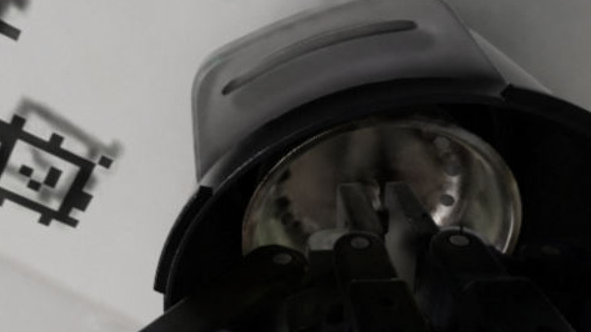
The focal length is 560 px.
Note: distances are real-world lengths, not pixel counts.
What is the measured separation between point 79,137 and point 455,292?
13.2cm

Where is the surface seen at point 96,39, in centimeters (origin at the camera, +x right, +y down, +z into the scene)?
(-6.1, -3.9, 16.9)

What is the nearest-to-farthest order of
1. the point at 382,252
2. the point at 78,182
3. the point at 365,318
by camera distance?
1. the point at 365,318
2. the point at 382,252
3. the point at 78,182

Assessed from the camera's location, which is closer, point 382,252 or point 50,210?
point 382,252

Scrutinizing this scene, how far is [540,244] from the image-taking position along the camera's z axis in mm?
128

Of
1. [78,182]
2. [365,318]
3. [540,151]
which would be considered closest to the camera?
[365,318]

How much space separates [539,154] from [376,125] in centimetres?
6.4

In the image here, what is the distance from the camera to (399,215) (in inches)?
6.05

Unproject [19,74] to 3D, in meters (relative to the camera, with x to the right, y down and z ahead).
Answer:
(-0.087, -0.029, 0.174)

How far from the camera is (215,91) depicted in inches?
4.05

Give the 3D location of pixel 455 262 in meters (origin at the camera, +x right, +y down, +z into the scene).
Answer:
(0.034, 0.020, 0.121)

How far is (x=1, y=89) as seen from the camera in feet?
0.577

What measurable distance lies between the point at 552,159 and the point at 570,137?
0.88 inches

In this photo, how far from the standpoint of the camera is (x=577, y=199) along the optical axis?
0.157m

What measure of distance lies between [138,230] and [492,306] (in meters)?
0.143

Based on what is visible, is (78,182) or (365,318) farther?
(78,182)

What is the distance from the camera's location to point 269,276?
0.379 feet

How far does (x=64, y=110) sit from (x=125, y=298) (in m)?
0.085

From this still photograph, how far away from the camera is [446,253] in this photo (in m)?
0.124

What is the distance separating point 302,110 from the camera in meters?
0.108

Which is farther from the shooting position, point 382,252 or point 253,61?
point 382,252

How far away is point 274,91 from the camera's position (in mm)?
105

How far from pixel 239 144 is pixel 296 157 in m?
0.034
